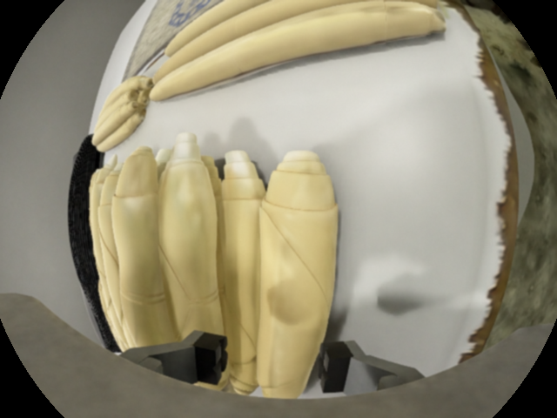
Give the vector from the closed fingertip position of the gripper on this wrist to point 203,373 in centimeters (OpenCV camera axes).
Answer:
(-2.6, -0.1, -1.8)

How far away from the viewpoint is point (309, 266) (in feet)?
0.290

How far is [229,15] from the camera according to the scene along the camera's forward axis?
12.7 cm

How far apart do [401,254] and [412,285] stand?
1.8 cm

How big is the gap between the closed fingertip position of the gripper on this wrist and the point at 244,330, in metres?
0.039

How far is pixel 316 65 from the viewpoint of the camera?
109 millimetres

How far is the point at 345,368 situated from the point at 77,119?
201.0 centimetres

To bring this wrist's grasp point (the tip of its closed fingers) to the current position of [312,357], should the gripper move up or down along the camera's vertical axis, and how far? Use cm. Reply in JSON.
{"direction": "down", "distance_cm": 2.0}

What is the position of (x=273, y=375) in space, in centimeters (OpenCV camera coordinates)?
(-0.3, 10.3, 9.8)

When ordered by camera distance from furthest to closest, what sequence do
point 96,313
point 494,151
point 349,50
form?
point 96,313 > point 349,50 > point 494,151

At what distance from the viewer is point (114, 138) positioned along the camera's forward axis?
10.21 inches

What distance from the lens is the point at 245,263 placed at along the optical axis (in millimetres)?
106

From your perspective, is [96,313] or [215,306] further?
[96,313]

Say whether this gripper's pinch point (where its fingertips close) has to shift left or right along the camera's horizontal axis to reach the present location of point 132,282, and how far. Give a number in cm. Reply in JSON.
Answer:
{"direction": "left", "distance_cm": 7.5}

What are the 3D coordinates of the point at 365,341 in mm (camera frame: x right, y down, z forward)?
(53, 80, 99)

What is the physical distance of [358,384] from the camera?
5.0 cm

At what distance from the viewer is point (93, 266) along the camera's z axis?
1.209 ft

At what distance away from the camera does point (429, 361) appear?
0.252ft

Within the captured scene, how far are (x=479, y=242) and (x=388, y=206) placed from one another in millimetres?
56

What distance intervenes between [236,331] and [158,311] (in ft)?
0.161

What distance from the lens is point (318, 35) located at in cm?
8.7

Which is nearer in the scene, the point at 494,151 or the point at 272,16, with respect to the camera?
the point at 494,151

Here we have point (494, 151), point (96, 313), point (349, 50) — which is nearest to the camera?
point (494, 151)

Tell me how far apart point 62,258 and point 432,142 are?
1.977 metres

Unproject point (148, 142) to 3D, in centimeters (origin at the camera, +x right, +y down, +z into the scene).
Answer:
(-16.6, -8.5, 21.7)

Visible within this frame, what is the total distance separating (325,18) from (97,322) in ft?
2.501

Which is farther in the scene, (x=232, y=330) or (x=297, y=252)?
(x=232, y=330)
